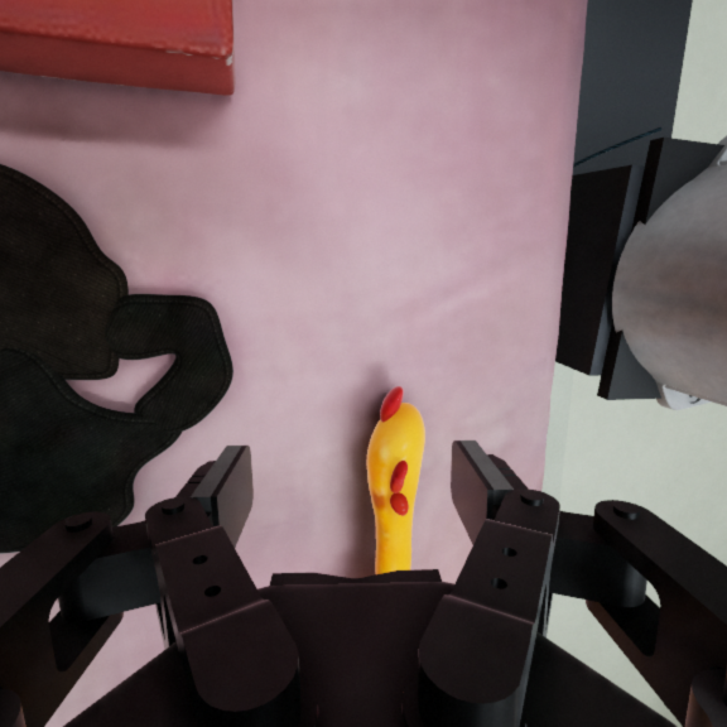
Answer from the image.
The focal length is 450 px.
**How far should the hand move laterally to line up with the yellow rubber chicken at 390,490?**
Right 2.3 centimeters

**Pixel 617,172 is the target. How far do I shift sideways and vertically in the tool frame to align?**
Right 17.7 centimeters / up 12.9 centimeters

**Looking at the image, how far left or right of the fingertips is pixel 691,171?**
Right 21.6 centimeters

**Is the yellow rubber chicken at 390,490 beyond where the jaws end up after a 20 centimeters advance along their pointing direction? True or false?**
False

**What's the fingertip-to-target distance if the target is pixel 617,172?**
28.0 centimeters

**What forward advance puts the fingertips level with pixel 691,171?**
16.1 centimeters

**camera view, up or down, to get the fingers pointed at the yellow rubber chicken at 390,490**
Down

